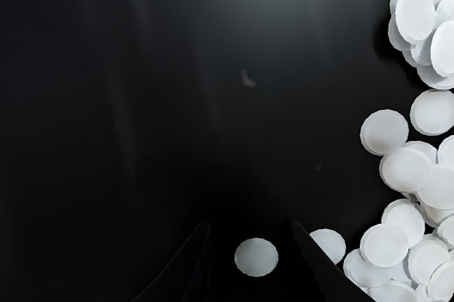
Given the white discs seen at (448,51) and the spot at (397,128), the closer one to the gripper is the spot at (397,128).
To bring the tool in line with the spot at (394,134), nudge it right.
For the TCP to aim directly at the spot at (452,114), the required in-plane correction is 2.6 inches right and 1.5 inches up.
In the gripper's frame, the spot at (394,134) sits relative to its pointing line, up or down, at 1.3 inches up.
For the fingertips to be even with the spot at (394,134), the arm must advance 0.5 inches.
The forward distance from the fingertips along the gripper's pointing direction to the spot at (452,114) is 0.6 inches.
